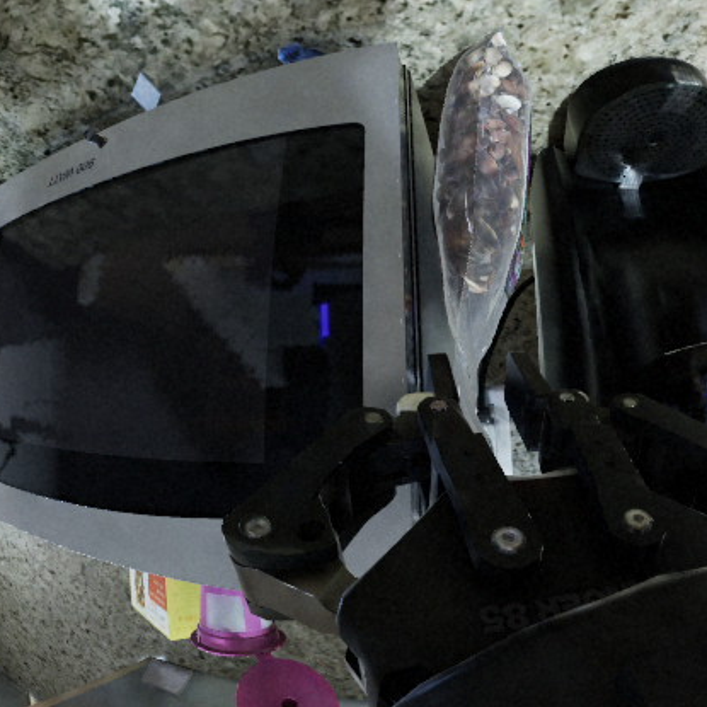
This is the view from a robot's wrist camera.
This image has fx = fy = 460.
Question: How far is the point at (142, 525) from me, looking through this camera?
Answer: Roughly 7 inches

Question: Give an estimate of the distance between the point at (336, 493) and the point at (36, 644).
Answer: Roughly 41 inches

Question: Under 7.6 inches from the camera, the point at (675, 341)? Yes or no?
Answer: No

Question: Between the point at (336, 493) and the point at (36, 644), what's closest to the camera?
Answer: The point at (336, 493)

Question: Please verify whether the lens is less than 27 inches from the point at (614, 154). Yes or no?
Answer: Yes

